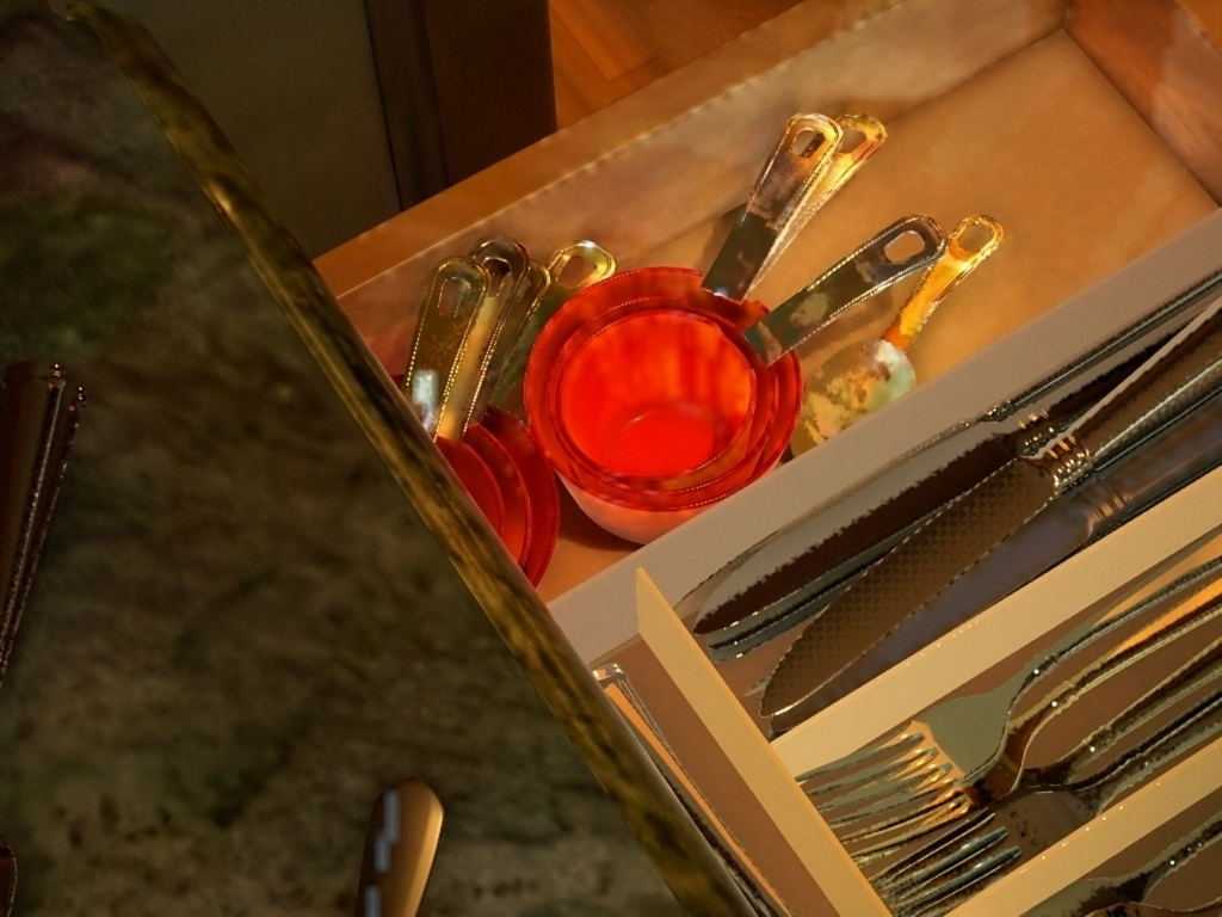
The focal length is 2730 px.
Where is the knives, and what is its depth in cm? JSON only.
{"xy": [1005, 499], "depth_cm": 84.7}
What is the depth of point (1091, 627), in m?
0.836
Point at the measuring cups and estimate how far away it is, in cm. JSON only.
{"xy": [432, 371], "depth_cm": 83.7}
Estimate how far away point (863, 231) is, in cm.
93.1
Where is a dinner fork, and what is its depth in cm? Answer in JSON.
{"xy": [1036, 816], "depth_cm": 81.4}
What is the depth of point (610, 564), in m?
0.875
